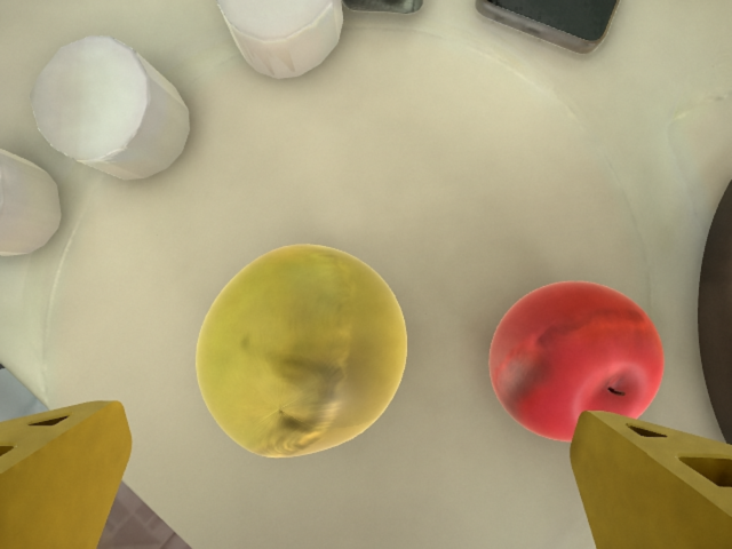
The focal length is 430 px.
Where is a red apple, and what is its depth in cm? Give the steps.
Pixel: (575, 344)
Opposite edges: (493, 386), (656, 329)
Span in pixels = sqrt((656 - 493)**2 + (386 - 329)**2) = 173 px
Physical span ~ 7.1 cm
Depth = focal length * physical span / span in pixels = 430 * 7.1 / 173 = 17.6 cm
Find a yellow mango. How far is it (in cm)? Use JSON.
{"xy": [294, 345], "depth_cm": 14.4}
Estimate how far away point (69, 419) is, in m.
0.08
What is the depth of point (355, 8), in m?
0.25
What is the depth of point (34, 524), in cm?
6.5
